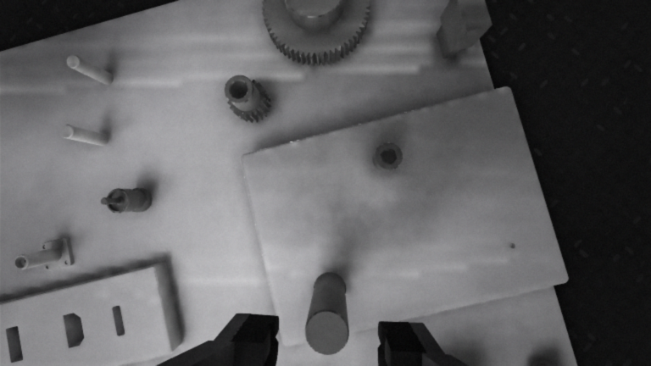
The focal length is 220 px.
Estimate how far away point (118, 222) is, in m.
0.135
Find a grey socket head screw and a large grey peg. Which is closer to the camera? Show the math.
Grey socket head screw: pixel (387, 159), depth ≈ 10.6 cm
Large grey peg: pixel (330, 309), depth ≈ 7.9 cm
Compare the depths: 7.9 < 10.6
Answer: large grey peg
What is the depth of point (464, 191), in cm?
11.3
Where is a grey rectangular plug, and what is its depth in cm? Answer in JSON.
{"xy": [476, 18], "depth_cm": 10.5}
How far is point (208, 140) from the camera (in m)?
0.135
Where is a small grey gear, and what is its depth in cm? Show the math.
Location: (247, 105)
Edge pixels: (232, 110), (262, 86)
Span in the image = √((262 - 232)² + (110 - 86)²) = 38 px
True span ≈ 2.2 cm
Depth = focal length × true span / span in the image = 220 × 2.2 / 38 = 12.7 cm
